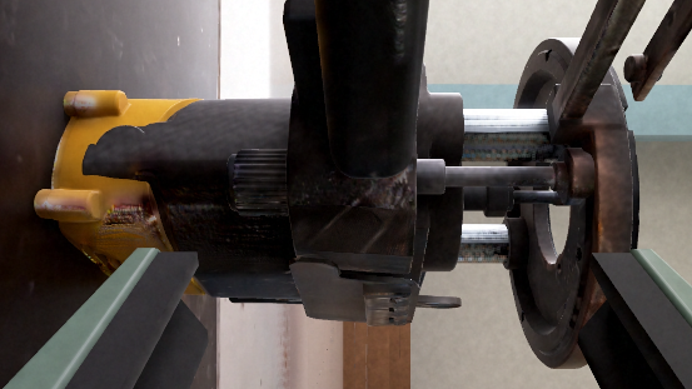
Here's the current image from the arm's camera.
1. Need depth of the spot at 431,213 from the camera. Answer in centimeters. Round it. Answer in JSON.
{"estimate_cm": 26}
2. How far into the scene is the spot at 6,149, counting from the camera in centimeters? Round it. Answer in JSON.
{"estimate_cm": 23}
3. how far the spot at 13,188 from the spot at 581,270
Answer in centimeters. Round it. Answer in JSON.
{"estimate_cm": 22}
4. Estimate the distance between the camera and the spot at 581,270. Answer in centimeters. Round it. Answer in JSON.
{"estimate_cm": 23}
